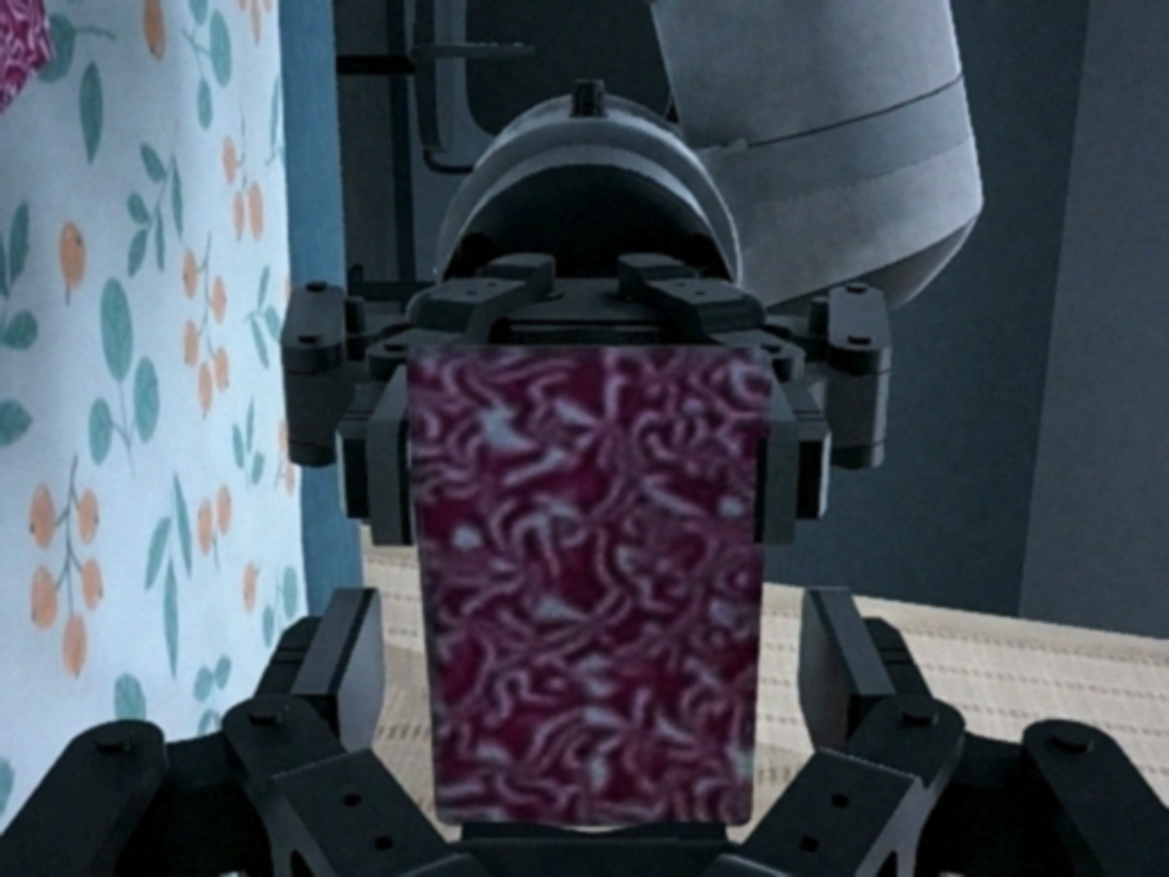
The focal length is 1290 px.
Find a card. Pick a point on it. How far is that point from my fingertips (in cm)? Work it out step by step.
Where the fingertips would meet: pixel (591, 636), depth ≈ 21.7 cm
Card: pixel (631, 542), depth ≈ 21.1 cm
Ahead = object depth − fingertip depth = 21.1 − 21.7 = -0.6 cm
Right of the fingertips ≈ 0.7 cm
Down from the fingertips ≈ -1.6 cm
Distance = √(ahead² + right² + down²) = √((-0.6)² + 0.7² + (-1.6)²) = 1.8 cm
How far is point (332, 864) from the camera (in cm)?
13.4
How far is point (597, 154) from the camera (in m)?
0.334
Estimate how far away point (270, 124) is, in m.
0.687
